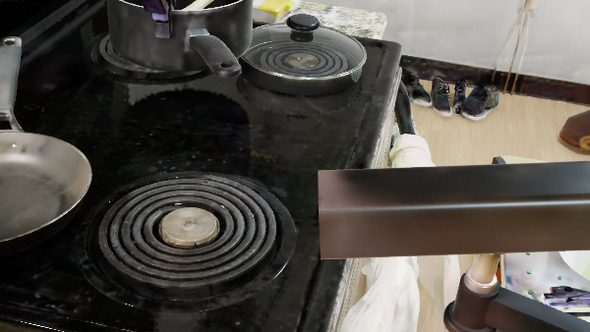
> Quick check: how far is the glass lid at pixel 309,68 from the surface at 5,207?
47.5 cm
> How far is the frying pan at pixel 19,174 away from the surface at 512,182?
66.2 cm
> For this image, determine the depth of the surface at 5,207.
76.5 cm
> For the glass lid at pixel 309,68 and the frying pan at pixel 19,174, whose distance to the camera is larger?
The glass lid
